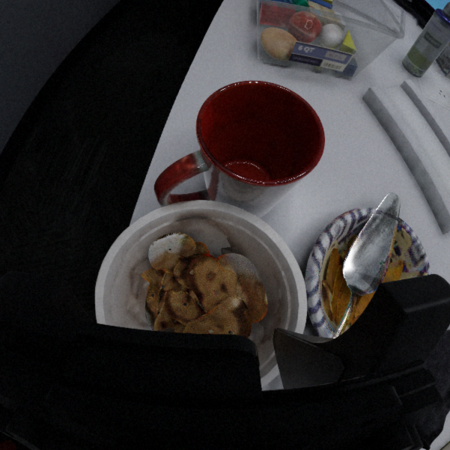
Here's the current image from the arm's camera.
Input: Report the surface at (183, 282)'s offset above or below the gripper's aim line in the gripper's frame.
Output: Shift 0.5in down.
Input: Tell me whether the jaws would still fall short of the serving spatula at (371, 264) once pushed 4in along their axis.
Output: no
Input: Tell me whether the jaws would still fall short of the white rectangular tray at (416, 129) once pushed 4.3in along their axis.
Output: yes
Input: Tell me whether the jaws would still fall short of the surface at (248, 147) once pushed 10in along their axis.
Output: no
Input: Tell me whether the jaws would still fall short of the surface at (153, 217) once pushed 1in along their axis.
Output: yes
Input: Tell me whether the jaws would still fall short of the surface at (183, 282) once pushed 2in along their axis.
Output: yes
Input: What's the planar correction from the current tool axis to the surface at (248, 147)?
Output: It's 0.9in right and 3.2in up.
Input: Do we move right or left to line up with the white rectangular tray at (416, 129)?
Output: Hmm, right.
